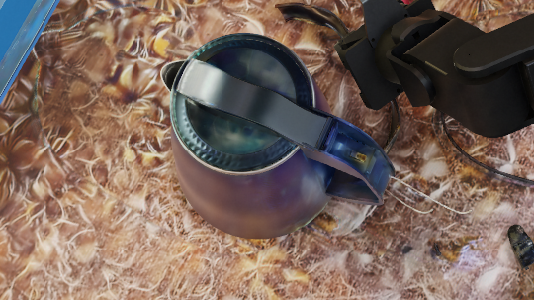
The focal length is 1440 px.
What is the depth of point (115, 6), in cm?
145.1
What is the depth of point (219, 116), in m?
1.204
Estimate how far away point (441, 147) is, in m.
1.404
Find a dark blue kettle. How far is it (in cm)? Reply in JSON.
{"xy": [260, 184], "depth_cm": 121.4}
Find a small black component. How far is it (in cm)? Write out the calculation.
Position in the image: (523, 241)
Opposite edges: (512, 224), (531, 264)
Size in the image = √((531 - 512)² + (264 - 224)²) = 44 px
True size ≈ 4.2 cm
Distance = focal length · true size / size in the image = 1440 · 4.2 / 44 = 137.5 cm
